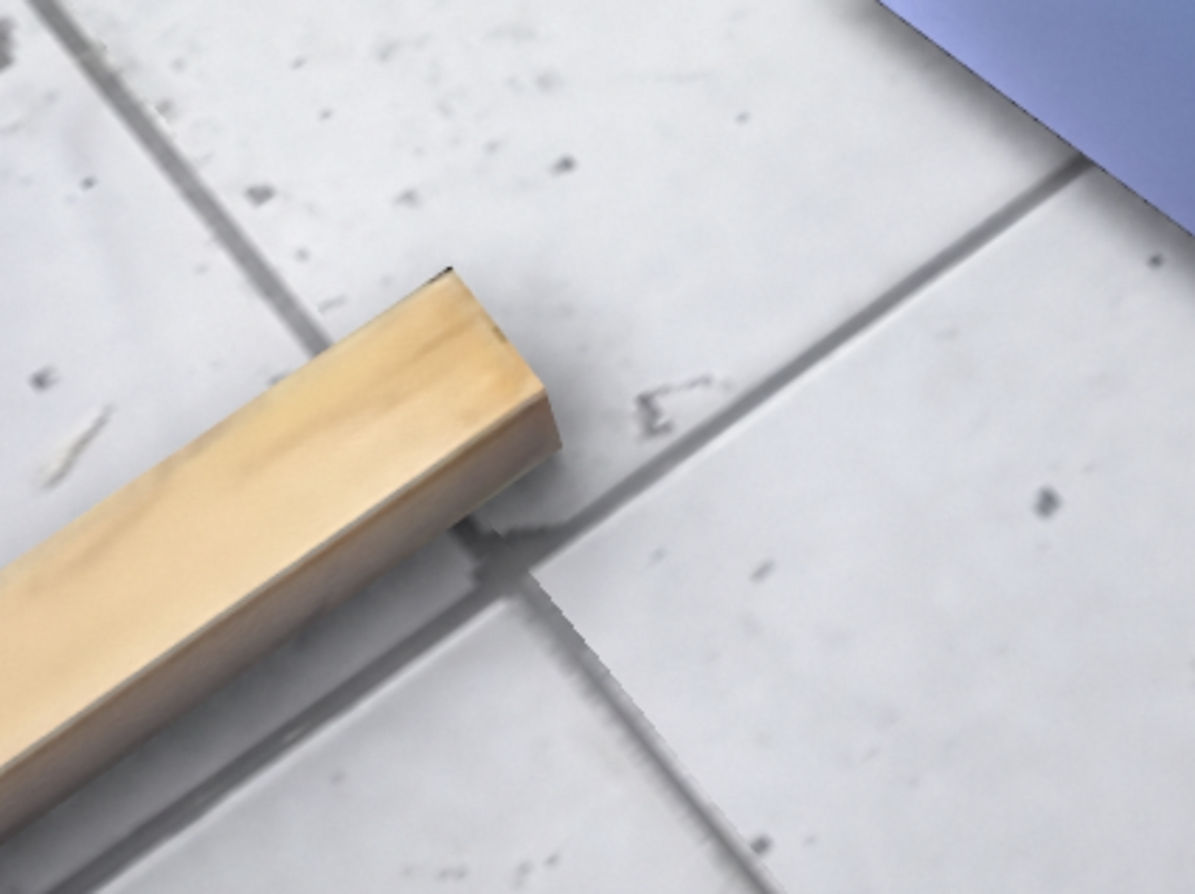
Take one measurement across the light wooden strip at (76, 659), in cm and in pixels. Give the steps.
Real size ≈ 3.7 cm
Opposite edges: (8, 562), (139, 747)
Size in the image = √((139 − 8)² + (747 − 562)²) = 227 px
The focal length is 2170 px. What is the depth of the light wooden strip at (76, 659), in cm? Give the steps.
Depth = focal length × real size / size in the image = 2170 × 3.7 / 227 = 35.4 cm
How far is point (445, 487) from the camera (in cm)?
35.8
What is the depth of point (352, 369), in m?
0.35
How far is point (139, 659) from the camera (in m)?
0.34
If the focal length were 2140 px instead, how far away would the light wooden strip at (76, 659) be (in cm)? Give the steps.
Depth = focal length × real size / size in the image = 2140 × 3.7 / 227 = 34.9 cm
